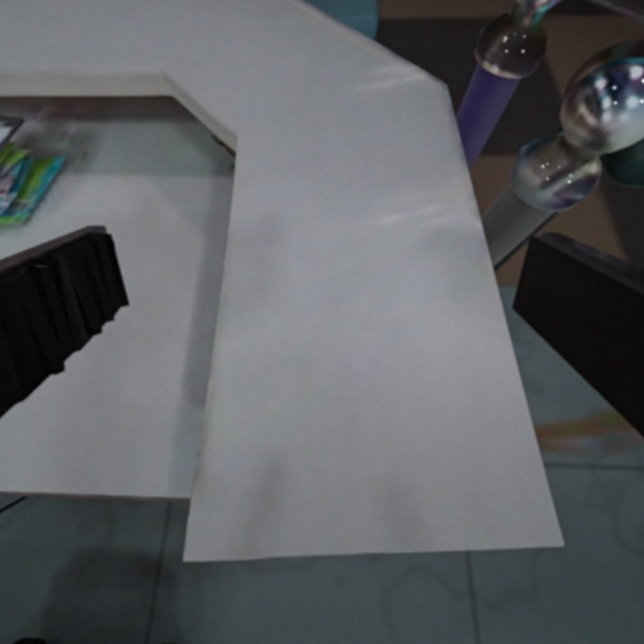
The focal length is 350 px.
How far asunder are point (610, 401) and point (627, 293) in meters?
0.02

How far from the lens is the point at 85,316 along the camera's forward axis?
0.238 feet

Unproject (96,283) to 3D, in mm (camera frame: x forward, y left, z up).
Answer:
(73, 49, 13)

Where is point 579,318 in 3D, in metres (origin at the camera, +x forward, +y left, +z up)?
(0.066, -0.047, 0.005)

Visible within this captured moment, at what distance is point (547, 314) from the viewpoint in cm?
7.5

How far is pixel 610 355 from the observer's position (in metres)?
0.06

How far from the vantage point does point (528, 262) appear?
0.08 meters

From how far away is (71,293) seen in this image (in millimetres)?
66

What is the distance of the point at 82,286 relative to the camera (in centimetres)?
7.0

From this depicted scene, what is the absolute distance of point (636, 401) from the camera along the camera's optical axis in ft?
0.18

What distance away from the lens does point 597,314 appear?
0.203 ft

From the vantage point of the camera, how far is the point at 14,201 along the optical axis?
44.1 cm

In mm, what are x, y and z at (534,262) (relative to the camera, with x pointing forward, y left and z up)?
(78, -47, 18)
